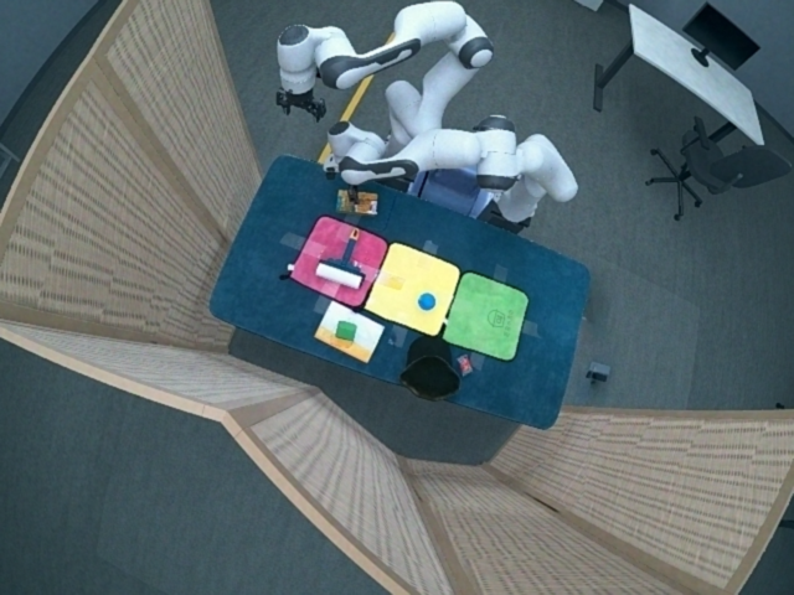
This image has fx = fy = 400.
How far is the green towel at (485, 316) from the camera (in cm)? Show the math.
Actual size ≈ 34.9 cm
Edges: (458, 284), (517, 354)
Size in the image = sqrt((517 - 458)^2 + (354 - 284)^2) = 92 px
Distance from the camera = focal length * actual size / size in the image = 400 * 34.9 / 92 = 151.7 cm
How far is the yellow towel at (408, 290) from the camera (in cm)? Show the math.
Actual size ≈ 28.9 cm
Edges: (398, 323), (421, 250)
Size in the image = sqrt((421 - 398)^2 + (323 - 250)^2) = 77 px
Distance from the camera = focal length * actual size / size in the image = 400 * 28.9 / 77 = 150.1 cm
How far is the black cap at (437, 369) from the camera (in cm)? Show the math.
Actual size ≈ 19.8 cm
Edges: (407, 359), (460, 378)
Size in the image = sqrt((460 - 407)^2 + (378 - 359)^2) = 56 px
Distance from the camera = focal length * actual size / size in the image = 400 * 19.8 / 56 = 141.4 cm
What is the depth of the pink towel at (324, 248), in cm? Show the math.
Actual size ≈ 38.0 cm
Edges: (285, 233), (379, 270)
Size in the image = sqrt((379 - 285)^2 + (270 - 233)^2) = 101 px
Distance from the camera = focal length * actual size / size in the image = 400 * 38.0 / 101 = 150.5 cm
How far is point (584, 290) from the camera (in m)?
1.57
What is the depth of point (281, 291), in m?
1.41
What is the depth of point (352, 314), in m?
1.42
